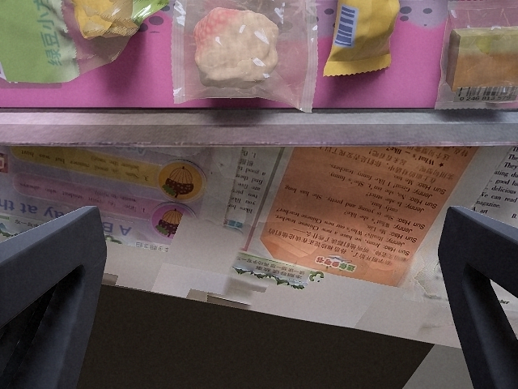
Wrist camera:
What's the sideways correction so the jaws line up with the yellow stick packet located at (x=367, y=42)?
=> right 4.5 cm
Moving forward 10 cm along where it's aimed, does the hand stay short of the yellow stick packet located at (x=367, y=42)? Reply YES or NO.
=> YES
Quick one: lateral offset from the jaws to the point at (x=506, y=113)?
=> right 12.5 cm
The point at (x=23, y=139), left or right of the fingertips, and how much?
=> left 11.5 cm
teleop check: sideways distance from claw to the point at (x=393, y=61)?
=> right 6.3 cm
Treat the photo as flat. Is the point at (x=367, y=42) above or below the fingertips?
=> above
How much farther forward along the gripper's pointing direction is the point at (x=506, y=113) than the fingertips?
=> 14.7 cm
